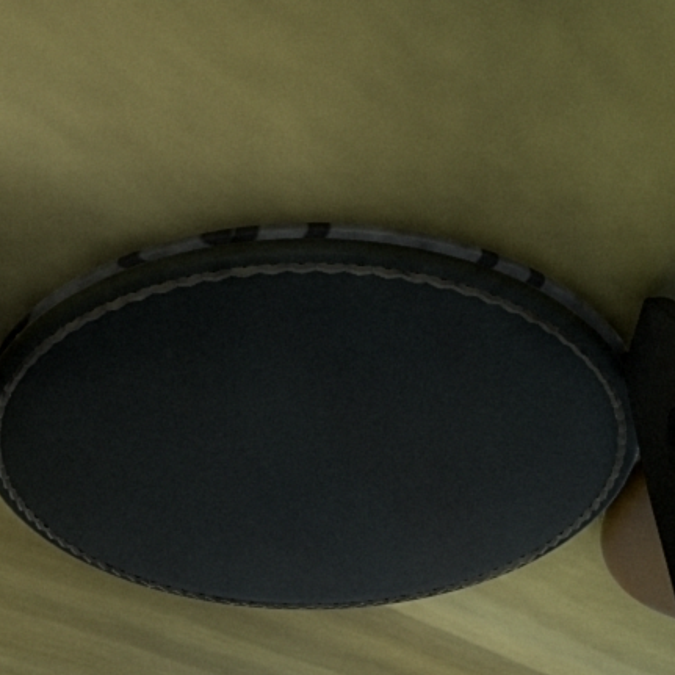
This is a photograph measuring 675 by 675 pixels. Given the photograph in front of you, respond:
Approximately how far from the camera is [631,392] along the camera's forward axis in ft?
0.392

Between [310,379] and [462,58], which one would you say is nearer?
[462,58]

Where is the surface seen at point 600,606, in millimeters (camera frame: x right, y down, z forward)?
(57, 58, 192)

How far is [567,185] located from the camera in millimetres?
100

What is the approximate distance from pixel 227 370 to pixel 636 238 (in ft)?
0.183

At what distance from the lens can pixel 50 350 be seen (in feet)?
0.379

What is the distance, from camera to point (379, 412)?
12.7cm

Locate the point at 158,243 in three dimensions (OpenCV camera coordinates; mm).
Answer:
(-22, -12, 106)

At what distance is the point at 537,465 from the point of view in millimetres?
139

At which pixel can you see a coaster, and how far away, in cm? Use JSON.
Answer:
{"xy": [434, 448], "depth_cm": 13.5}

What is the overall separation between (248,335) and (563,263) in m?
0.041

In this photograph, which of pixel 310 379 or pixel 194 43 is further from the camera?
pixel 310 379

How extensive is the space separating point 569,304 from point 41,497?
89 mm

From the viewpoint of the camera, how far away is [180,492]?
14.4 cm

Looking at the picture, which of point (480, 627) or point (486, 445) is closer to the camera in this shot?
point (486, 445)

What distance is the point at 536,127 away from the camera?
9.4cm

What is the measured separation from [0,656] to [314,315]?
0.471 ft

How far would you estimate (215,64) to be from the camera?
8.7 centimetres
